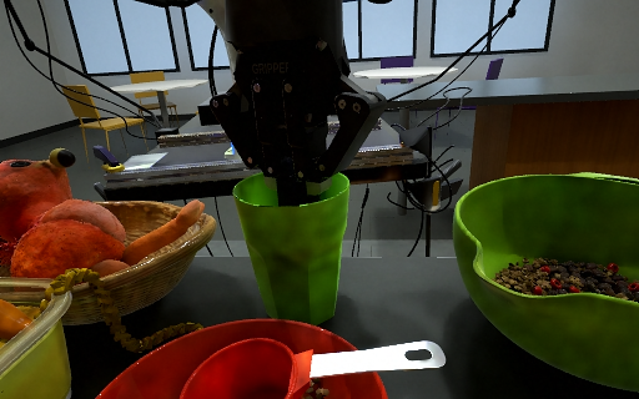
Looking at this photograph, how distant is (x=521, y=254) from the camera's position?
33.6cm

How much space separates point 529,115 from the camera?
1.80 metres

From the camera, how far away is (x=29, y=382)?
0.21 meters

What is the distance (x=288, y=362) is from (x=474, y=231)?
19.2 centimetres

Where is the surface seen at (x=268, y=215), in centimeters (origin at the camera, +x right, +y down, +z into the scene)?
(-3.3, 1.0, 25.3)

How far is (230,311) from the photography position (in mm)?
332

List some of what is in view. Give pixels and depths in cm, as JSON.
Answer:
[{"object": "yellow knitted strip", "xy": [81, 274], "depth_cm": 24.8}, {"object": "green bowl", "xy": [602, 231], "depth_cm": 32.6}, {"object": "red measuring scoop", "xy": [262, 363], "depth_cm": 22.6}]

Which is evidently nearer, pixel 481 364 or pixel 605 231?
pixel 481 364

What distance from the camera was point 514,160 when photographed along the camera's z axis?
1.88 meters

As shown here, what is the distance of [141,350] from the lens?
0.28 meters

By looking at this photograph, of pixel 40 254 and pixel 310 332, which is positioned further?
pixel 40 254

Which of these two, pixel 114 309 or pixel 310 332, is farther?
pixel 114 309

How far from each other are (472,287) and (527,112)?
5.995 ft

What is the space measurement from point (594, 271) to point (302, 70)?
0.28 meters

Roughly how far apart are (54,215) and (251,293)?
170 millimetres

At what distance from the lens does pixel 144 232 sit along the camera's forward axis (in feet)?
1.35

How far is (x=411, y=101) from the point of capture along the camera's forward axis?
5.817ft

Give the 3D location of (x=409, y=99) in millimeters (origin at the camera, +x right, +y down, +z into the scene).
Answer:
(417, -463, 1795)
